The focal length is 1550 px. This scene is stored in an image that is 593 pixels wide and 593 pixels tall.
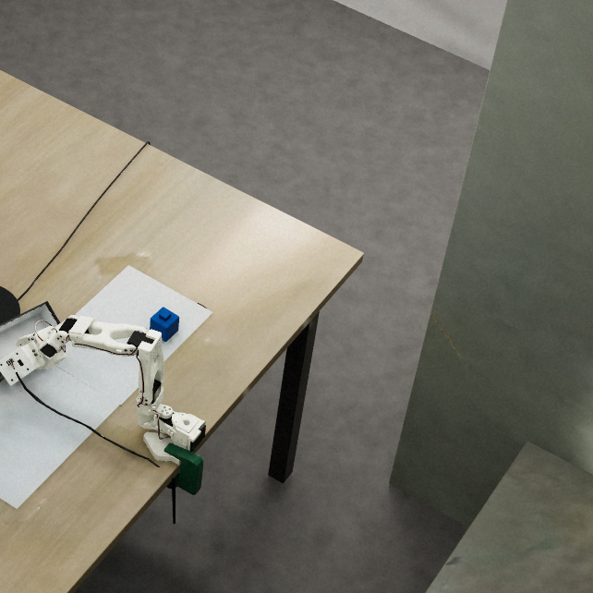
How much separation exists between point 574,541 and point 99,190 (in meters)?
1.244

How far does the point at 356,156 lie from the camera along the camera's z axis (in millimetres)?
4594

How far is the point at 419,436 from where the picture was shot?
141.75 inches

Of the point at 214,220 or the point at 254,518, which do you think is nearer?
the point at 214,220

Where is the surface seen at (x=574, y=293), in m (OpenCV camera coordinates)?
(0.551, -0.006, 3.070)

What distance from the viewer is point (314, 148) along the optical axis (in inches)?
181.14

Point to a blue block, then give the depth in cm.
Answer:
(165, 324), 298.8 cm

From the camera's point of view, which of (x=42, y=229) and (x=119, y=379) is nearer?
(x=119, y=379)

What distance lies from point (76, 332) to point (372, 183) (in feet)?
6.383

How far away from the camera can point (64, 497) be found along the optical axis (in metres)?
2.743

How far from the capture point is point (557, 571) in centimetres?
317.5

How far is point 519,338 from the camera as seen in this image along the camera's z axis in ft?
10.598

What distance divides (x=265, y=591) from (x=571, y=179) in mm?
1237

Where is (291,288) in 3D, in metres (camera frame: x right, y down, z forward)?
(-0.010, -0.016, 3.153)

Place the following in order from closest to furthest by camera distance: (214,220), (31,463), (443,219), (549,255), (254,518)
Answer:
(31,463), (549,255), (214,220), (254,518), (443,219)

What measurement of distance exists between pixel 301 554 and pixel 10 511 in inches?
41.69

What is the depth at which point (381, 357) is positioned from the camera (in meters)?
4.056

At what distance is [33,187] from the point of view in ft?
10.758
